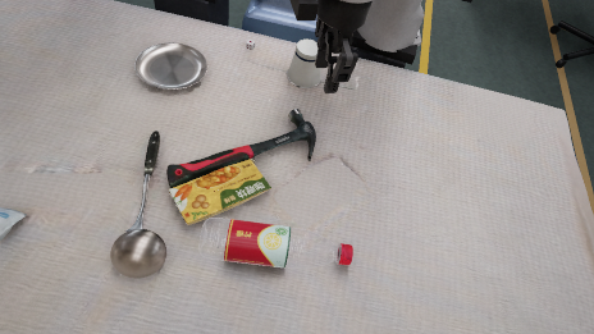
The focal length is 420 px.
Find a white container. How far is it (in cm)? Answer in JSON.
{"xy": [301, 69], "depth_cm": 87.7}
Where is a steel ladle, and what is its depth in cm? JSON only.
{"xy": [144, 252], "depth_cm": 59.5}
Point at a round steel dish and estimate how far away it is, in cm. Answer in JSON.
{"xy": [155, 65], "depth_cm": 86.3}
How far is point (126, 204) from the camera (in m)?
0.674
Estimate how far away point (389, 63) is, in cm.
103.3
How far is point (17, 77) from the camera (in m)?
0.783
